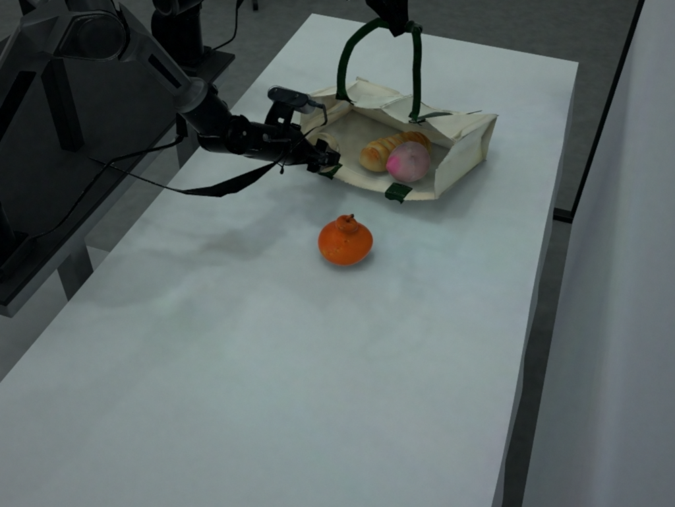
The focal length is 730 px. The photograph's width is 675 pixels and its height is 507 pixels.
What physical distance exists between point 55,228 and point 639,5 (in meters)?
1.585

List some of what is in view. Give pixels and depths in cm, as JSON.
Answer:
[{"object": "pink round food", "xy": [410, 162], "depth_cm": 126.1}, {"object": "orange", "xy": [342, 245], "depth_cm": 116.4}]

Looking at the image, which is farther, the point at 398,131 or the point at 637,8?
the point at 637,8

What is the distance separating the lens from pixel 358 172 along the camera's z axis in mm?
1341

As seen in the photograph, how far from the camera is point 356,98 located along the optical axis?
1344 millimetres

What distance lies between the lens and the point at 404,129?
1463 mm

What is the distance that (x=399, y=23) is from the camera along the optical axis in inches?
44.26

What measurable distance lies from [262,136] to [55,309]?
0.916m

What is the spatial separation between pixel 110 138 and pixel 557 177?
0.900 m

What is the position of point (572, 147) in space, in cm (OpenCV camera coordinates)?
(87.9, -39.6, 273.8)

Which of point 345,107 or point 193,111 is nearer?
point 193,111

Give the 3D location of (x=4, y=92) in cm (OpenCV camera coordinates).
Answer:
(-41.4, -20.0, 91.1)

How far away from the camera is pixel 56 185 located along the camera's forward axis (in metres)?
1.201

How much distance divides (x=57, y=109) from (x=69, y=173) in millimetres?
105

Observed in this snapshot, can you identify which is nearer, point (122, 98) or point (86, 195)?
point (86, 195)

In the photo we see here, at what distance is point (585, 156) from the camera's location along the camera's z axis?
8.859ft

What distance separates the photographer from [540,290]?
86.55 inches

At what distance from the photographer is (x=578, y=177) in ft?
8.552
